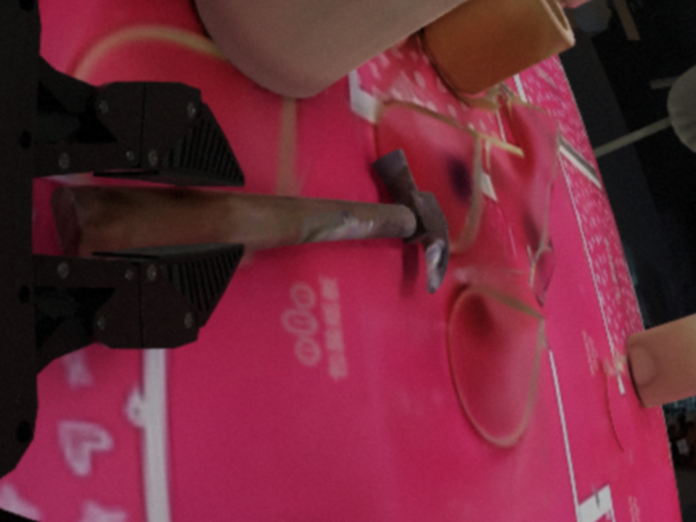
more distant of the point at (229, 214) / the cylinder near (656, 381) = The cylinder near (656, 381)
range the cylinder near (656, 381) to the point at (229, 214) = 71.8cm
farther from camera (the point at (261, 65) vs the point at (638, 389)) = The point at (638, 389)
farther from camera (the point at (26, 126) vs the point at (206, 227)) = The point at (206, 227)
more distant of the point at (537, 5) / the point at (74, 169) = The point at (537, 5)
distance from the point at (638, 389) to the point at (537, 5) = 57.6cm
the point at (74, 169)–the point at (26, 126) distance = 3.4cm
